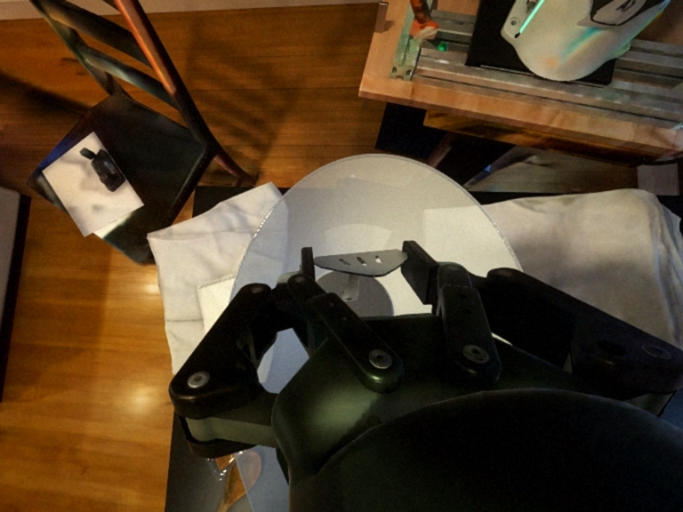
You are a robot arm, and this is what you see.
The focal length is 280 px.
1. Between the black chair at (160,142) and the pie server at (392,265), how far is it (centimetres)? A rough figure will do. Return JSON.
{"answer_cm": 97}
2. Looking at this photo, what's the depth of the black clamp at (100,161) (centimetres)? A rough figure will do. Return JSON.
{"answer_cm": 76}
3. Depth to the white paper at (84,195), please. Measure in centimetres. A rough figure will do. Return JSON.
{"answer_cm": 77}
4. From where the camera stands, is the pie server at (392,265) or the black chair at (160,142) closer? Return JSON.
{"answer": "pie server"}
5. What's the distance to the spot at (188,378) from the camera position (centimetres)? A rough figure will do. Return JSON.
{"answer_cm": 7}
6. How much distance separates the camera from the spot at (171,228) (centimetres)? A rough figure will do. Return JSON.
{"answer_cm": 45}
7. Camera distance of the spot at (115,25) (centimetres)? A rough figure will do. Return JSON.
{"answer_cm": 53}
